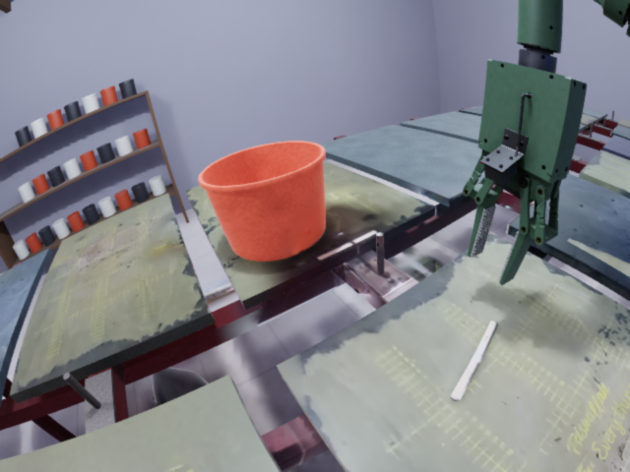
Q: How far does the orange bucket at [273, 218] sit from pixel [541, 246] in m?
A: About 0.467 meters.
Q: At what distance from the camera does pixel [383, 432] appear in m?
A: 0.244 meters.
Q: What distance is the orange bucket at [273, 218] from the camera at in m?
A: Estimated at 0.457 meters.
Q: Depth estimate for pixel [559, 454], please. Use m.
A: 0.168 meters or so.
Q: Work out which of the white wooden slat at [484, 342] and pixel [565, 112] is closer to the camera.
A: pixel [565, 112]
Q: Tell me whether pixel [625, 255] is closer to the camera than pixel [371, 470]. (Y/N)
A: N
Q: Compute the depth of pixel [541, 246] in camera coordinates. Use m.
A: Depth: 0.439 meters.
